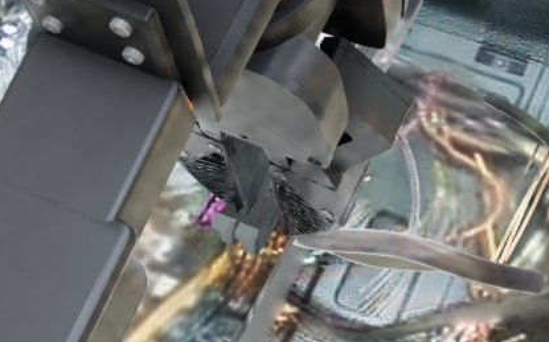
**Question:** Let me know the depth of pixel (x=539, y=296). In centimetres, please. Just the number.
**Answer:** 59.7

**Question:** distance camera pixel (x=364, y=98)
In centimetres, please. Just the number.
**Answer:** 31.6

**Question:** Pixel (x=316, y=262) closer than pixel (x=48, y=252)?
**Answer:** No.

